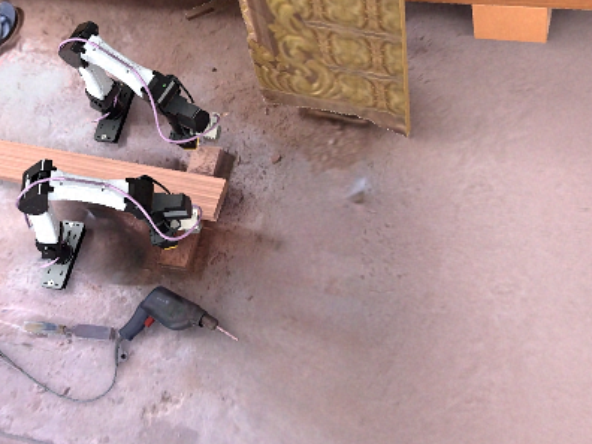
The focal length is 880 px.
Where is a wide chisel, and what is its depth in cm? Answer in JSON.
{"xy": [91, 332], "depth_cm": 233.7}
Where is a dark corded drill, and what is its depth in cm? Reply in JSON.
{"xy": [174, 310], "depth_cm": 224.8}
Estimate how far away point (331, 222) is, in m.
2.304
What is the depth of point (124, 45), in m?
2.708
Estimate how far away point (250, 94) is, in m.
2.523
